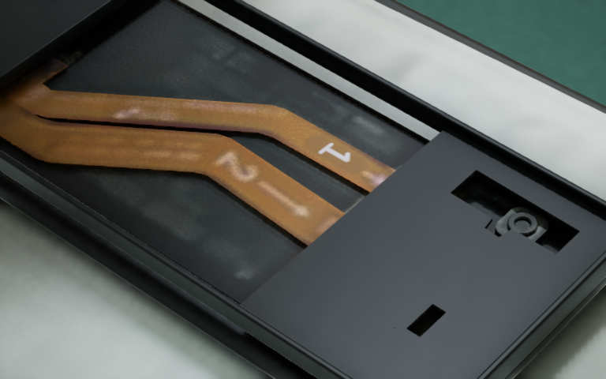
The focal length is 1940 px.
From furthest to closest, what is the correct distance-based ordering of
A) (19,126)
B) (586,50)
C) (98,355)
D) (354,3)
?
(586,50) > (354,3) > (19,126) > (98,355)

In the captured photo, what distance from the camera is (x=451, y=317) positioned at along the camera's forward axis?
1.413ft

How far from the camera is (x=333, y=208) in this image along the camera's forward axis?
46.0 cm

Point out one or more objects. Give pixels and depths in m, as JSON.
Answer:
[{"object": "orange flex cable", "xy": [44, 135], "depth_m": 0.478}]

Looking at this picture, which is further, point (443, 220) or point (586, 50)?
point (586, 50)

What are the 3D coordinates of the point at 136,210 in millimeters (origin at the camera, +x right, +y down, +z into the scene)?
(-40, 5, 461)

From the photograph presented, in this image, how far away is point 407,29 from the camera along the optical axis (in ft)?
1.708

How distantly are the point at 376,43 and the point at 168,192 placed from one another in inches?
3.25

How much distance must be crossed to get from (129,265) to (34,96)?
2.41 inches

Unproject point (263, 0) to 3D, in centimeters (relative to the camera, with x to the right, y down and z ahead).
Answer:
(-1.1, -5.2, 52.9)

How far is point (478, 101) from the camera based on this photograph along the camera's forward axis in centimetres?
50.0

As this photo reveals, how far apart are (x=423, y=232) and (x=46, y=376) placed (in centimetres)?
9.2

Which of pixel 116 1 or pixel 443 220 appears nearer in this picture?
pixel 443 220

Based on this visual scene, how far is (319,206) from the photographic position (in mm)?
460

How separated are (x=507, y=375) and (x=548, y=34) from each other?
0.247m

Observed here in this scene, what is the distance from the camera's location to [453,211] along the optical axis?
454mm

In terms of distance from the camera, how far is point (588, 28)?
65.7cm

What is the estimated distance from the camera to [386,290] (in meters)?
0.437
